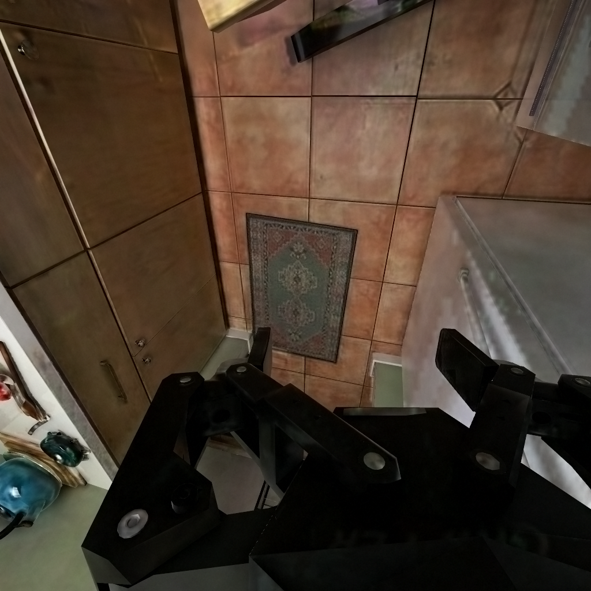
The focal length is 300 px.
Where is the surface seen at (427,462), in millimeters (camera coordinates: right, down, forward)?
(33, 41, 75)

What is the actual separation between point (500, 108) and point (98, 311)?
136.4 centimetres

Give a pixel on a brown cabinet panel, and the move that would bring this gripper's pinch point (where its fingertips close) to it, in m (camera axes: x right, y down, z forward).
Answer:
(47, 303), offset (-0.627, -0.001, 0.560)

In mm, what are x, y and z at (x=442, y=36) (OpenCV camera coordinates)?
(433, -764, 895)

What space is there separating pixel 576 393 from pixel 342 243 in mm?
1250

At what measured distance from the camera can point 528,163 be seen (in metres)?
1.003

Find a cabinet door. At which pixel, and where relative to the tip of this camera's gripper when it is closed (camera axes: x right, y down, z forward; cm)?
(132, 276), offset (-55.5, -8.3, 80.7)

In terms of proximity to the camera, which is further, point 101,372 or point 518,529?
point 101,372

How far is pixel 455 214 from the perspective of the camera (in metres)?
0.903

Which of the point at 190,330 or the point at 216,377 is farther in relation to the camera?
the point at 190,330

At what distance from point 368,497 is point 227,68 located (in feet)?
4.438

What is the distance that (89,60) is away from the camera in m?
0.742

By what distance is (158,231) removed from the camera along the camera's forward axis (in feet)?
3.492

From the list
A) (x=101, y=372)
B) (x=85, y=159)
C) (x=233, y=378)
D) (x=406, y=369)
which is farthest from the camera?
(x=406, y=369)

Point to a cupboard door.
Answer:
(195, 343)

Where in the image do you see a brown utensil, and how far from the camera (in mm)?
(28, 408), 830 mm

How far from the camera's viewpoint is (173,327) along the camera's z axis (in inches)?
48.37

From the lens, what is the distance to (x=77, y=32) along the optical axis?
0.705 metres

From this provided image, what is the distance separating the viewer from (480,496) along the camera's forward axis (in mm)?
64

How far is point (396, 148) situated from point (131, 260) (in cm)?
97.7

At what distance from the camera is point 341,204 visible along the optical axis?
1.233 m
